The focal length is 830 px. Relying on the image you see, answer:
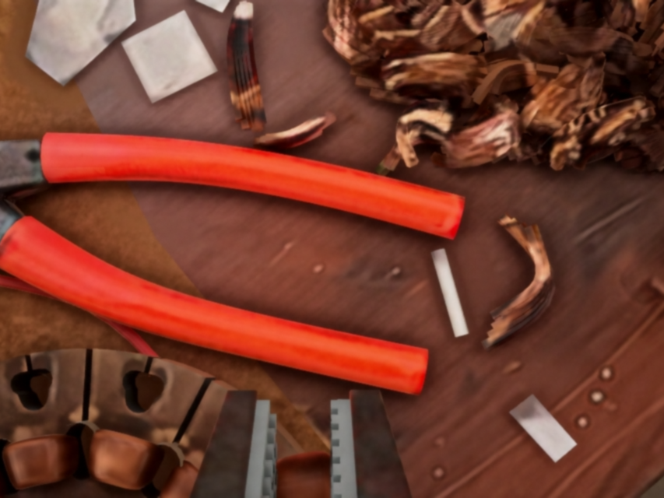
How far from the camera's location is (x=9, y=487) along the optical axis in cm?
19.1

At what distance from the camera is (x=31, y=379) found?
0.662 feet

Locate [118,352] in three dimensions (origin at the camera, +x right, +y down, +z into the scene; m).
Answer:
(-0.049, 0.024, 0.190)

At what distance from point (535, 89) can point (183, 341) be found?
0.111 m

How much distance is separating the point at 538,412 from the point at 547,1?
0.335 ft

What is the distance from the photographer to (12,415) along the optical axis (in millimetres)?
188

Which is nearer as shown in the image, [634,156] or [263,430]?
[263,430]

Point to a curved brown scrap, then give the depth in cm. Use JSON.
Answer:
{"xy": [518, 311], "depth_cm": 20.8}

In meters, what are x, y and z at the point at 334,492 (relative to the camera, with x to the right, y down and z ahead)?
(0.000, 0.032, 0.109)

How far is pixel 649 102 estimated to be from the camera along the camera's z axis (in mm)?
218

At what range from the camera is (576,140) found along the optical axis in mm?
208

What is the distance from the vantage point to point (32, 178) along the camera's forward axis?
0.207 metres

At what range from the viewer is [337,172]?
0.684 feet

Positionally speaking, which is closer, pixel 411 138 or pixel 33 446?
pixel 33 446

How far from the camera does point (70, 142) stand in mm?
208

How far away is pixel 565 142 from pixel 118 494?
136mm

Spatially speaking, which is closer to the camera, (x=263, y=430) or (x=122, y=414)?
(x=263, y=430)

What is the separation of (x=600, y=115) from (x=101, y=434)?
0.139 m
